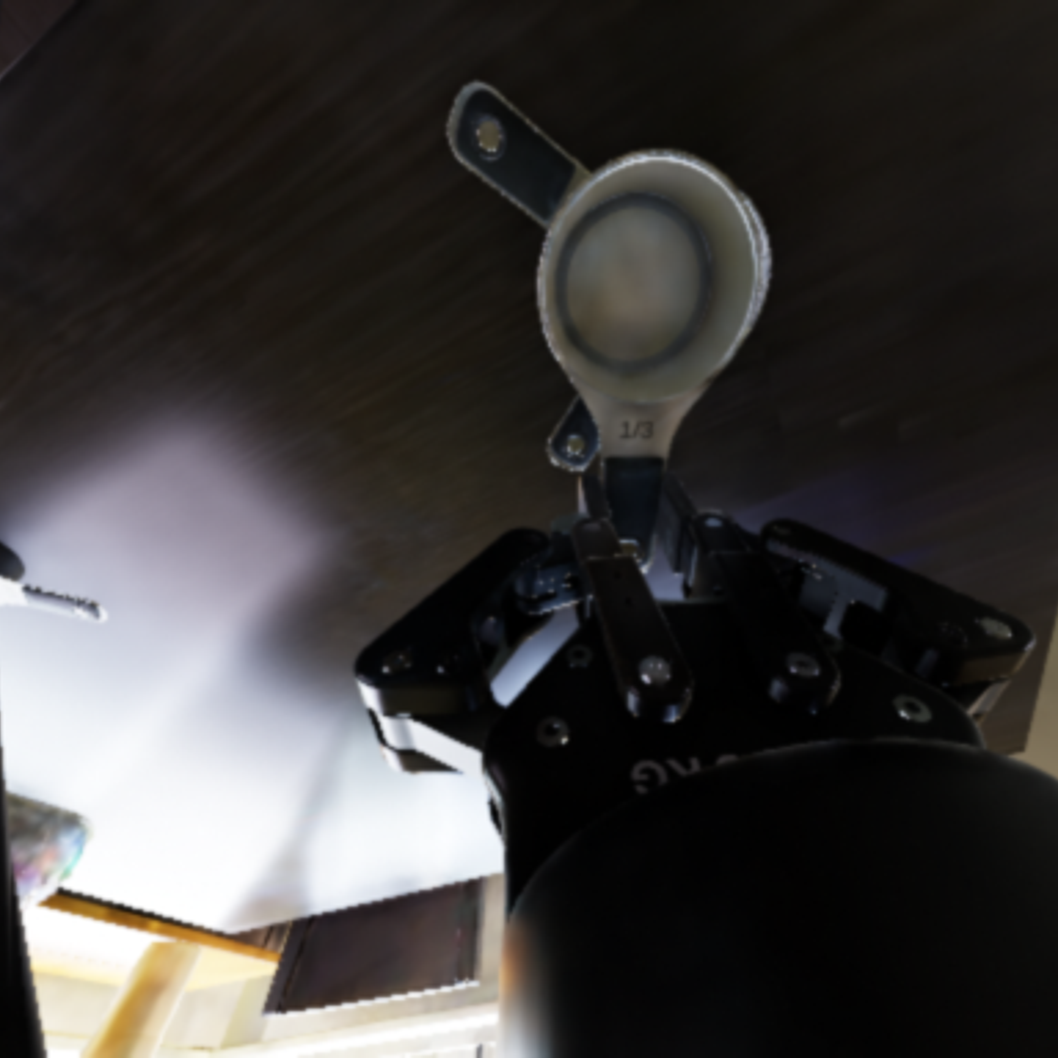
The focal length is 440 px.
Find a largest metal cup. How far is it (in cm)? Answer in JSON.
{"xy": [524, 163], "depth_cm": 17.3}
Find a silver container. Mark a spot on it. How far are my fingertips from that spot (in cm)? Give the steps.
Where the fingertips would meet: pixel (626, 496), depth ≈ 17.1 cm
Silver container: pixel (668, 219), depth ≈ 14.4 cm
Ahead = object depth − fingertip depth = 14.4 − 17.1 = -2.7 cm
Right of the fingertips ≈ 1.1 cm
Down from the fingertips ≈ -8.9 cm
Distance = √(ahead² + right² + down²) = √((-2.7)² + 1.1² + (-8.9)²) = 9.4 cm
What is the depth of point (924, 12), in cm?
18.8
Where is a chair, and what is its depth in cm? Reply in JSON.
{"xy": [414, 951], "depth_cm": 75.6}
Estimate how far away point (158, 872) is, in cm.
69.1
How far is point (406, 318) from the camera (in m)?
0.249
